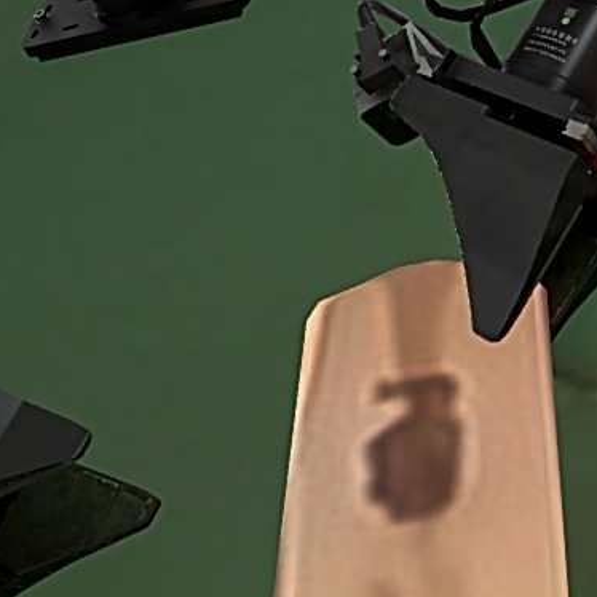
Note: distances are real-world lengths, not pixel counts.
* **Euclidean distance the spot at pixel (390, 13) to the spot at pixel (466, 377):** 22.9 cm
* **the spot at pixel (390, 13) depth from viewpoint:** 55.0 cm
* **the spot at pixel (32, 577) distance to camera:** 42.9 cm
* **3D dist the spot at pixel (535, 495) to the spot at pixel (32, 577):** 20.7 cm
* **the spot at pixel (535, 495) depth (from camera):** 37.6 cm
